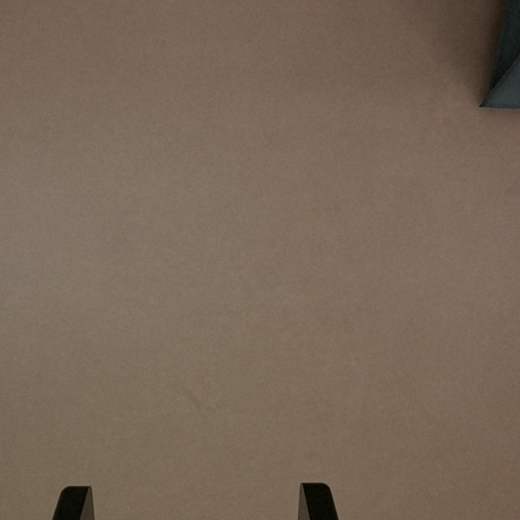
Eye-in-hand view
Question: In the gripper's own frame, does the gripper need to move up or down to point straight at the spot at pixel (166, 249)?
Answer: It's down in the gripper's frame.

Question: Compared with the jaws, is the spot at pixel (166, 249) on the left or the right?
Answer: Left!

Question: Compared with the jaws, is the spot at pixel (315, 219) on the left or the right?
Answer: Right!

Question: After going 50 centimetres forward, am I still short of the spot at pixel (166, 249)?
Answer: no

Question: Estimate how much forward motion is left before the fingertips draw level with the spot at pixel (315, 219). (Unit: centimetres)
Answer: 26.6 centimetres or so.

